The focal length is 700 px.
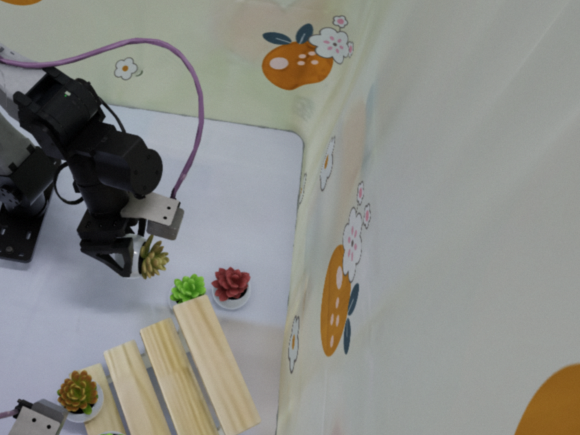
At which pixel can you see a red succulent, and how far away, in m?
(234,288), 1.129 m

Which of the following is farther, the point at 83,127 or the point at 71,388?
the point at 71,388

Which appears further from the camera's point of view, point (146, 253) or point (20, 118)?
point (146, 253)

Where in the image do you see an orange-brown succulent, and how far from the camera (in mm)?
(71, 398), 945 mm

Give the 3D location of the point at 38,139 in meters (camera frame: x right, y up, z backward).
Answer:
(-0.299, 0.092, -0.820)

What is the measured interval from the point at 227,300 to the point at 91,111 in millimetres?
425

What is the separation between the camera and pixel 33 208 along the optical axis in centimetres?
109.9

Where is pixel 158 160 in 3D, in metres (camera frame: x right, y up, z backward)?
(-0.161, 0.069, -0.846)

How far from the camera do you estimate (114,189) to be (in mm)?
892

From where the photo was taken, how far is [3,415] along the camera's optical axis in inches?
30.83

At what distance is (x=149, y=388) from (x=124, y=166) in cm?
35.8

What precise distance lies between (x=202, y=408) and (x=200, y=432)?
32mm

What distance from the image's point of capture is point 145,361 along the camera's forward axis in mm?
1057

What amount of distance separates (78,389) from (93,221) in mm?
237

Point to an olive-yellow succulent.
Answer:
(154, 258)

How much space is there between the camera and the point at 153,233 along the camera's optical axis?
91.5 centimetres

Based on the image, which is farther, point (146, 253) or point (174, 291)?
point (174, 291)

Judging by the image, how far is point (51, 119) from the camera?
78.9 centimetres

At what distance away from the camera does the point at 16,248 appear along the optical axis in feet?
3.58

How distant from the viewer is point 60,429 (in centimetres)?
85.9

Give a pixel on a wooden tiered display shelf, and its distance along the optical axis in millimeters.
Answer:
[219, 363], 938 millimeters
